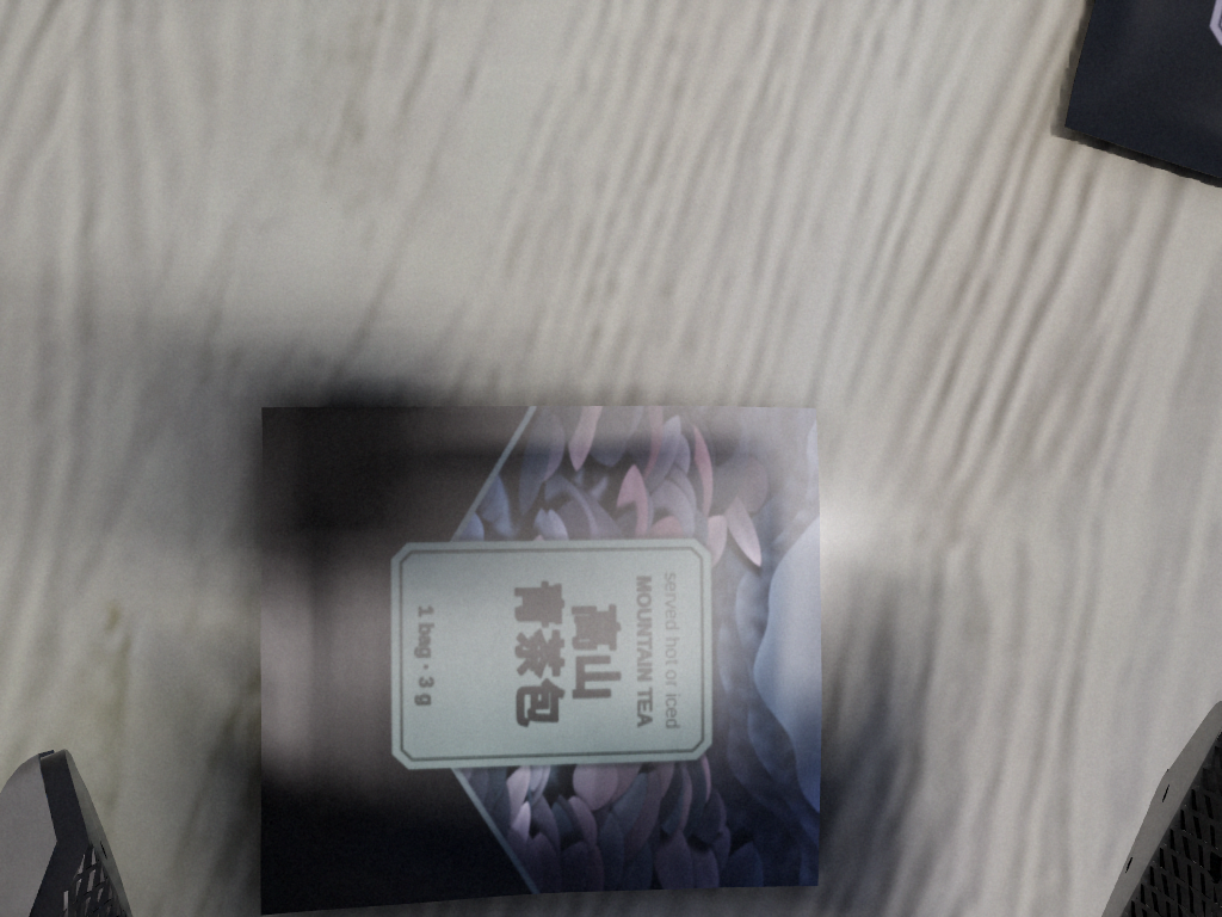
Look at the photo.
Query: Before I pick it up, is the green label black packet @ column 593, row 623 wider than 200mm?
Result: nope
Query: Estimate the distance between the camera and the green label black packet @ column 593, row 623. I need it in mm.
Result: Roughly 175mm from the viewpoint.
